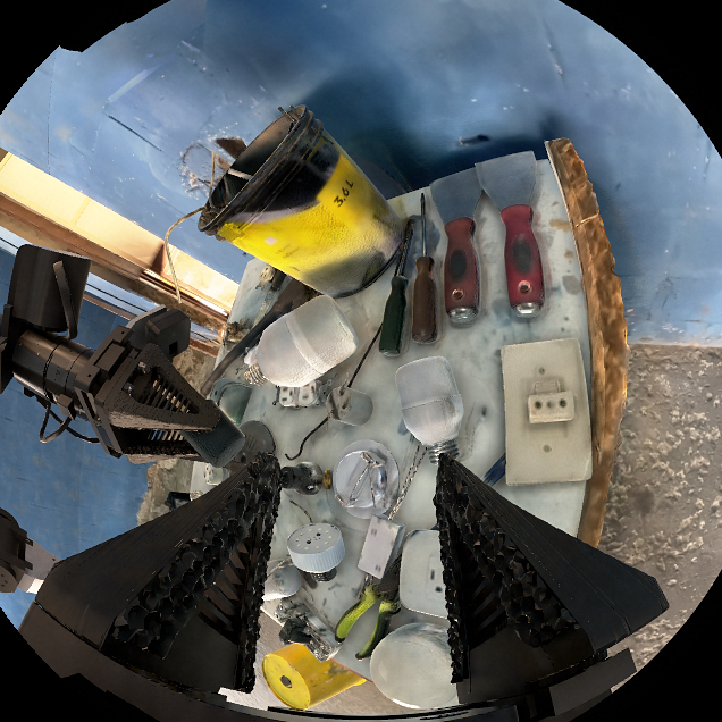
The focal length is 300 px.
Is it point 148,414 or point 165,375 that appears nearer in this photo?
point 148,414

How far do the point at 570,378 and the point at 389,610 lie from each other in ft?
0.807

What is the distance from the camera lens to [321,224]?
0.882ft

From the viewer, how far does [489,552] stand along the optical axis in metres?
0.050

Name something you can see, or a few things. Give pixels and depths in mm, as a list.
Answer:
- large white bulb (318, 328): 288 mm
- cream wall plate (546, 384): 196 mm

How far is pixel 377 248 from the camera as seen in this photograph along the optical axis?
0.325m

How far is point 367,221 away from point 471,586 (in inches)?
12.48

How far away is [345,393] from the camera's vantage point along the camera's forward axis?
0.284m

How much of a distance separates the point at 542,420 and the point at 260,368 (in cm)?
27.5

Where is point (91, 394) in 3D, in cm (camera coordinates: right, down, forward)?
(-17.6, 2.2, 14.0)

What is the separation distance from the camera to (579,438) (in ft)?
0.571

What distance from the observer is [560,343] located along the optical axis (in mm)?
203

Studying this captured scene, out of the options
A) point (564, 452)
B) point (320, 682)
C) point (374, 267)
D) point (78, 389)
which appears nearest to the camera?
point (78, 389)

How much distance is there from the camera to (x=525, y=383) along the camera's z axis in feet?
0.684

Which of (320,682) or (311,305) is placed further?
(320,682)

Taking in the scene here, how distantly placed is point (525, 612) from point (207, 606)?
6.4cm

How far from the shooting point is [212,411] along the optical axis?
196 millimetres

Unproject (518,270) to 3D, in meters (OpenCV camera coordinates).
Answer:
(0.135, -0.078, 0.227)
